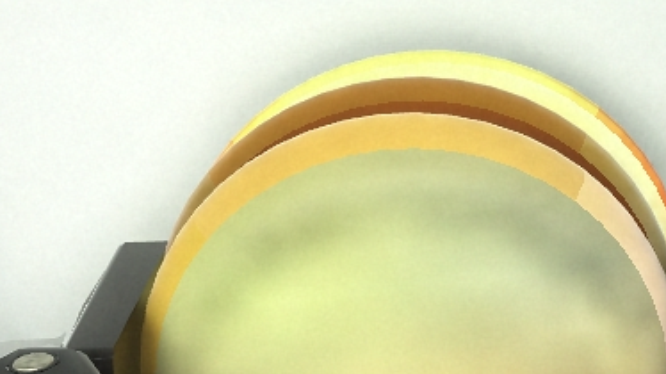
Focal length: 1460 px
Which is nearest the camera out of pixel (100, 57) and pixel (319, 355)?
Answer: Pixel (319, 355).
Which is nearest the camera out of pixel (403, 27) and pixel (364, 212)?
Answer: Pixel (364, 212).
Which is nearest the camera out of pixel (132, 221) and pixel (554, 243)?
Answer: Pixel (554, 243).
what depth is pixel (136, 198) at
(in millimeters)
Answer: Roughly 223 mm.
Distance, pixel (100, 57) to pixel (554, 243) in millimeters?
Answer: Roughly 84 mm.
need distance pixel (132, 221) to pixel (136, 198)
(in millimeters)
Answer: Roughly 4 mm.
